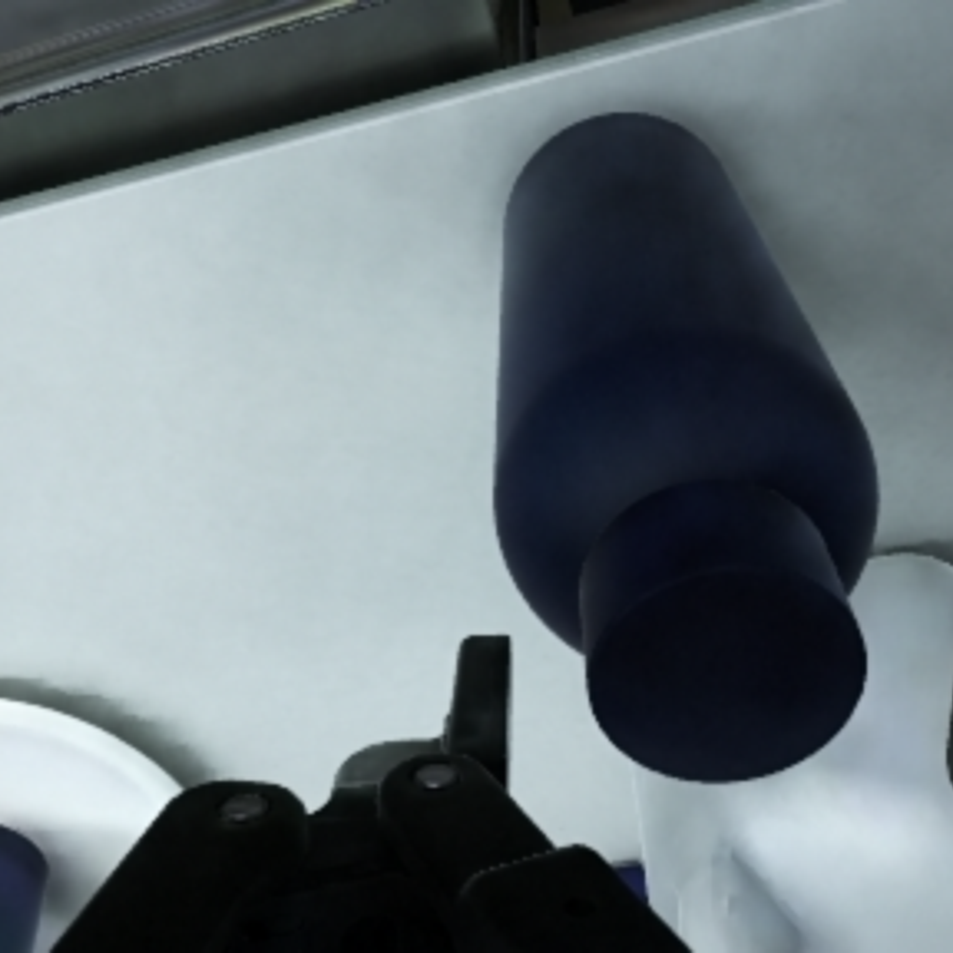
Input: is the dark blue bottle at 593,249 on the gripper's right side
Output: No
Input: how much up/down does the arm need to go, in the tool frame, to face the dark blue bottle at 593,249 straight on
Output: Up: 5.4 centimetres
Input: Based on this wrist cam shot, is point 550,411 left of where the TCP is now?
Output: Yes
Input: is point 4,623 more right than the gripper fingers
Output: No
Input: How far must the arm move sideways so the gripper is aligned with point 696,646?
Output: Left: 0.3 centimetres
Input: In its own camera frame, must the tool tip rise or drop to point straight at point 550,411?
Output: Up
Input: How much further along its pointing direction must the tool tip go to reach the level of point 4,623?
Output: 26.0 centimetres
